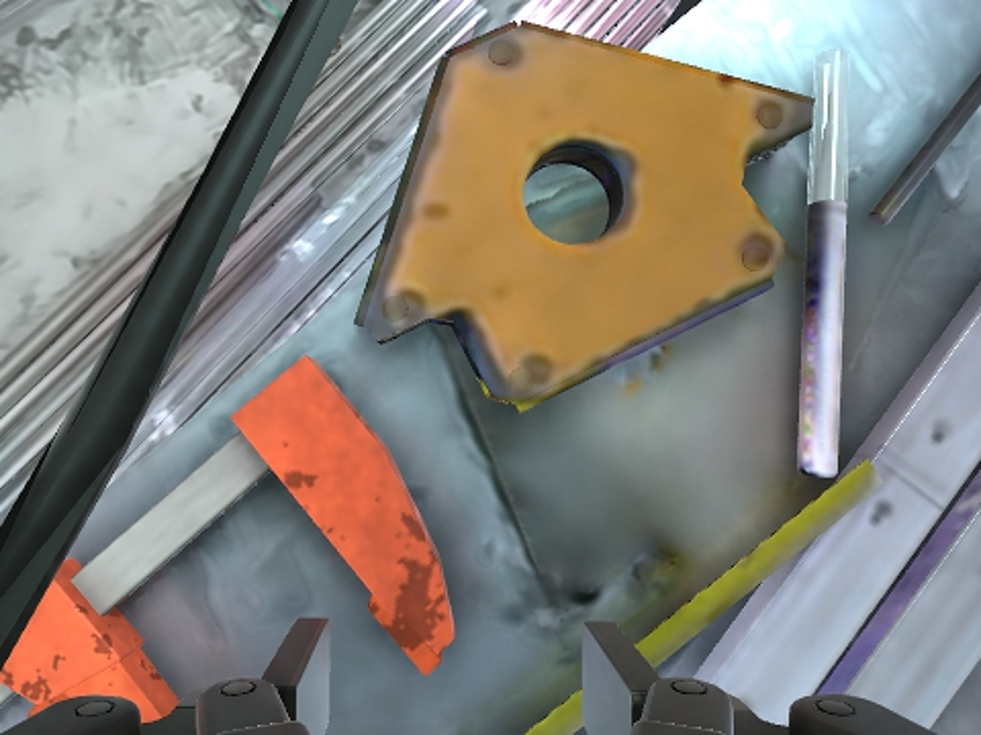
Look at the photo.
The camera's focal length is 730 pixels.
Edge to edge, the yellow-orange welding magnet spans 0.110m.
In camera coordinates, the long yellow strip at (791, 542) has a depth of 0.210m.
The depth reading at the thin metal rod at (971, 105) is 0.221m.
